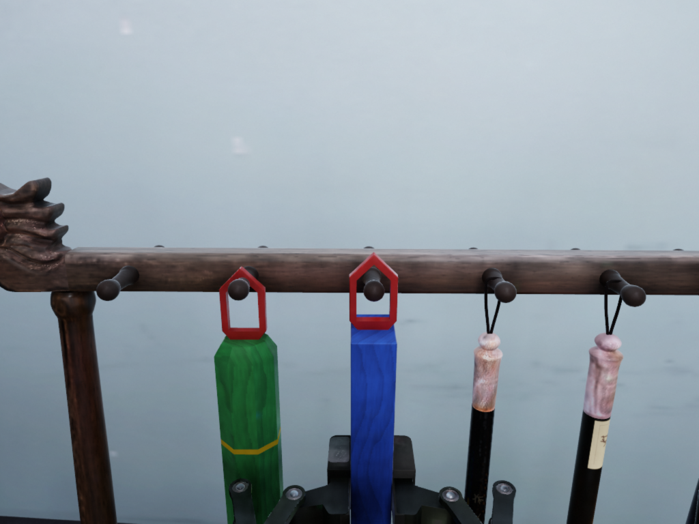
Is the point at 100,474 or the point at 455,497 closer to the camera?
the point at 455,497

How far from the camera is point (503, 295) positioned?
0.16 meters

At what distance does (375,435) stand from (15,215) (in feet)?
0.46

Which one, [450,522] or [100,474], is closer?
[450,522]

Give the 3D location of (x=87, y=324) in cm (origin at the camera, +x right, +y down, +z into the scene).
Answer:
(-9.5, 2.3, 19.2)

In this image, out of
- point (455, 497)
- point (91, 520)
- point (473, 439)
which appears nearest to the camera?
point (455, 497)

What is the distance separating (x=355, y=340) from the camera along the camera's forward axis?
15.9cm

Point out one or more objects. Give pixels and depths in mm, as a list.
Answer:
- blue brush (379, 381): 163 mm
- dark wooden brush stand (58, 265): 183 mm
- black hanging brush (484, 400): 183 mm

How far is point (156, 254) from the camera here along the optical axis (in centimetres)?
18.2

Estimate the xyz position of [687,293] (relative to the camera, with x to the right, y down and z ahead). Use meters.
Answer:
(0.116, 0.011, 0.182)

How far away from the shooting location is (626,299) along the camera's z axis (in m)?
0.16

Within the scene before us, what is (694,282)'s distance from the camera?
0.593 feet

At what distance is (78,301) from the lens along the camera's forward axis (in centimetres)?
18.6

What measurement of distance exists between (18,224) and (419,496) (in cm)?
16.1

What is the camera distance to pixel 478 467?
0.625 ft

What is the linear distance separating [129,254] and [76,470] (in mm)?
93

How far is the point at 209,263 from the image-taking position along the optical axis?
0.18 meters
